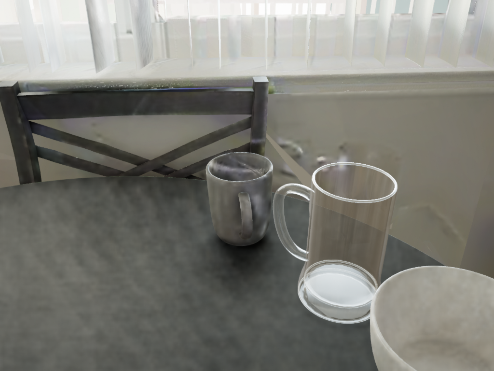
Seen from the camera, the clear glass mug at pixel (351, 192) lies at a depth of fifty-six centimetres.
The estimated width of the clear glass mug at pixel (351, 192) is thirteen centimetres.
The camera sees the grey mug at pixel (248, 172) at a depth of sixty-nine centimetres.
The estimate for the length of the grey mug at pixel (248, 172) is thirteen centimetres.
